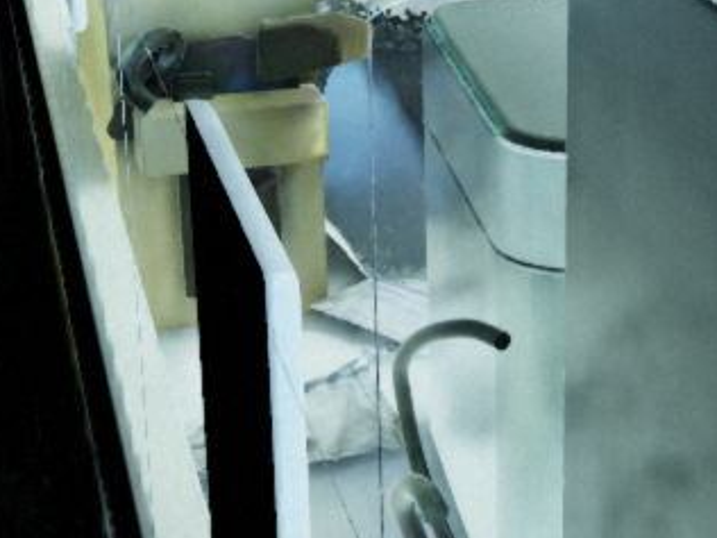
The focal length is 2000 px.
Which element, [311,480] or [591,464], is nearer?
[591,464]

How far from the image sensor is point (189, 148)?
453mm

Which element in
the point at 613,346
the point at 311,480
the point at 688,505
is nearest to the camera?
the point at 688,505

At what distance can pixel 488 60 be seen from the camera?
861mm

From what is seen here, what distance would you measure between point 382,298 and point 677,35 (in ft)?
2.105

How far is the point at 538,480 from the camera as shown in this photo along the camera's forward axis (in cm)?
80.4

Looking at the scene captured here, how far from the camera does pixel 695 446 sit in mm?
540

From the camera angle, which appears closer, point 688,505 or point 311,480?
point 688,505

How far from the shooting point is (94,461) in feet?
3.423

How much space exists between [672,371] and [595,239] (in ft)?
0.245

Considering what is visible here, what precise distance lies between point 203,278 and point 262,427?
8.5 cm

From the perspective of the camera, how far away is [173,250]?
113.5 centimetres

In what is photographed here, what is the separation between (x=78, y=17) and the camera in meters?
0.971

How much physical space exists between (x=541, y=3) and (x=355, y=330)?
0.267 metres

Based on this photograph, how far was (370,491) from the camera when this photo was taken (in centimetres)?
96.0

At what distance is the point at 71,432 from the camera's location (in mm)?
1658

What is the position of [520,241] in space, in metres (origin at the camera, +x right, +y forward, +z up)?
(0.063, 0.772, 0.011)

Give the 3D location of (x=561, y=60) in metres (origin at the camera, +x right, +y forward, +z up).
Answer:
(0.088, 0.858, 0.090)

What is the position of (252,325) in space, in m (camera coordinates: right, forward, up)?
(-0.020, 0.372, -0.011)

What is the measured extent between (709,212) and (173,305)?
26.22 inches

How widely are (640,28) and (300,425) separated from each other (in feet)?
0.760

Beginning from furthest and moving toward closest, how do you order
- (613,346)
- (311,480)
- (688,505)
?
(311,480)
(613,346)
(688,505)
